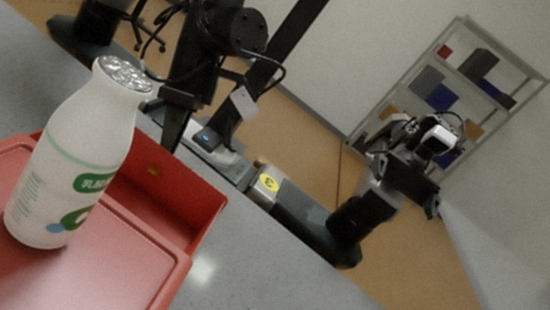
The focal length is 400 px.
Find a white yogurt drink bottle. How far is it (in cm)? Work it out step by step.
Position in the image: (51, 216)
Edge pixels: (30, 246), (127, 61)
Size in pixels = sqrt((127 - 30)^2 + (246 - 61)^2) = 209 px
Real size ≈ 13.9 cm
Depth = focal length * real size / size in pixels = 400 * 13.9 / 209 = 26.6 cm
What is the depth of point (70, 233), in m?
0.279
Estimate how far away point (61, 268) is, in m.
0.281
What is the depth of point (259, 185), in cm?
78.4
